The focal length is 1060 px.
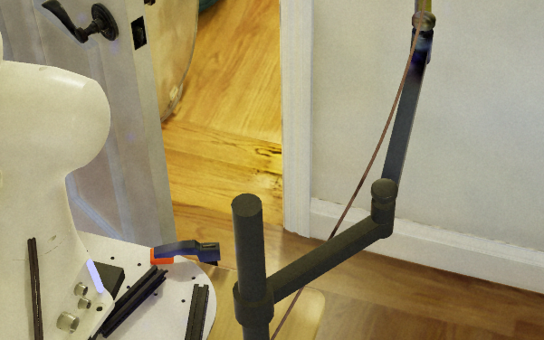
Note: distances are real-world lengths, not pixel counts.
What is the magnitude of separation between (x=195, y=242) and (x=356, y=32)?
738mm

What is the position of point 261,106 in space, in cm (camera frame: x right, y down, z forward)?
(-2.9, -17.1, 284.9)

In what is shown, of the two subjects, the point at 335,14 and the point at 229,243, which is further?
the point at 229,243

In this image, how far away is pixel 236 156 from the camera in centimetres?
272.7

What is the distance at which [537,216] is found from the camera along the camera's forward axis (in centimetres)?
226.2

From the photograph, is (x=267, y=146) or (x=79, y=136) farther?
(x=267, y=146)

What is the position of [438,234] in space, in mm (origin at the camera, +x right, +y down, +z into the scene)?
(376, 146, 2393)

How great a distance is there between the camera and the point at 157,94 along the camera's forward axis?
8.930ft

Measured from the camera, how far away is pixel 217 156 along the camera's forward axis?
2728 mm

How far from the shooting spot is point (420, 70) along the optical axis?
4.184 ft

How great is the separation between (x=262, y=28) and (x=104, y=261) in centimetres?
168.5

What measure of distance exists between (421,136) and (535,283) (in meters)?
0.486

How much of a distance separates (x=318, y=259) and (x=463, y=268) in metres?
1.389

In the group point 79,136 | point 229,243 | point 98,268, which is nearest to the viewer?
point 79,136

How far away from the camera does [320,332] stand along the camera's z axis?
2364 mm

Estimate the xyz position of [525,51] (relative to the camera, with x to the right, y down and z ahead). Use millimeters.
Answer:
(466, -217, 1954)

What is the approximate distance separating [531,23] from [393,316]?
789mm

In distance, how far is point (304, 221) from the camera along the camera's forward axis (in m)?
2.506

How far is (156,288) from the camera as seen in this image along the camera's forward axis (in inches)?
56.74

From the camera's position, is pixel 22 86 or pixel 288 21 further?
pixel 288 21

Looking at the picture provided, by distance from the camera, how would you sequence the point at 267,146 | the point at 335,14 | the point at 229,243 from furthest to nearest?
the point at 267,146, the point at 229,243, the point at 335,14

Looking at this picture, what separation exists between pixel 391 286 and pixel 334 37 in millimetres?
662

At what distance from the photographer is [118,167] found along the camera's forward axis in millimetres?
2031
